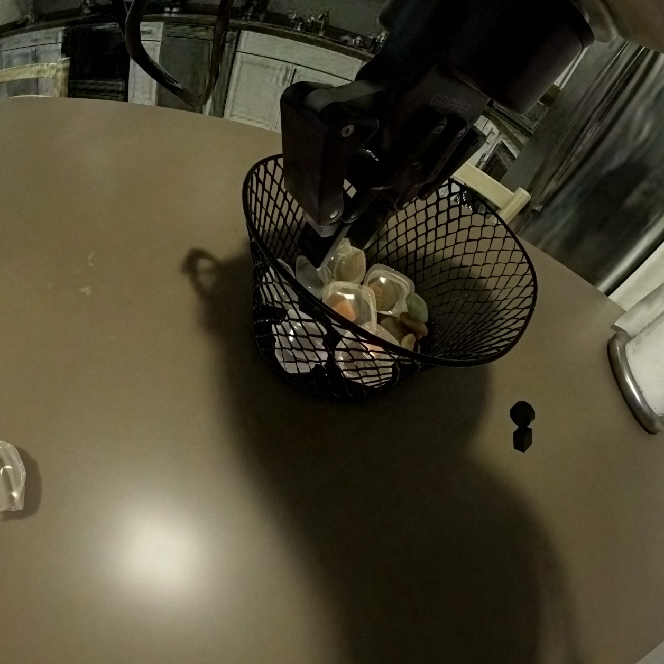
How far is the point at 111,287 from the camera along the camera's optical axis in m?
0.209

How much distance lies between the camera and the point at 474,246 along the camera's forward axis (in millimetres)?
408

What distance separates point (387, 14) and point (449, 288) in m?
0.278

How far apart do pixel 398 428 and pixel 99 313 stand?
0.223 meters

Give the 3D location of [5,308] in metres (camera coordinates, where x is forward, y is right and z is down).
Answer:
(0.165, -0.244, -0.018)

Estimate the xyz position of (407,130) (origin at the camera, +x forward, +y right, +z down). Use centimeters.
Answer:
(11.4, 3.0, -8.0)

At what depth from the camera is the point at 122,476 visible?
14.6 cm

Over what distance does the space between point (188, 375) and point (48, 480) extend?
0.112m

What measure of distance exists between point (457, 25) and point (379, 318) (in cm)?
20.5

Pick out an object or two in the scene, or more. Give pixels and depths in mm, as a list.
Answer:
- wooden chair [61, 71]: 448 mm
- black basket [475, 361]: 129 mm

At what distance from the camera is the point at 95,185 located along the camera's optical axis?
0.263 meters

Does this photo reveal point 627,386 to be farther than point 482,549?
Yes

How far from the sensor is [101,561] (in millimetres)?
114

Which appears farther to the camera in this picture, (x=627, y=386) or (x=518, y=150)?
(x=518, y=150)

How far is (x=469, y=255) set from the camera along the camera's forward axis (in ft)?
1.272

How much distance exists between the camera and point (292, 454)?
7.34 inches

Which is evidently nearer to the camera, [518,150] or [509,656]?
[509,656]

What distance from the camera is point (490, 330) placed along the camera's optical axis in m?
0.184
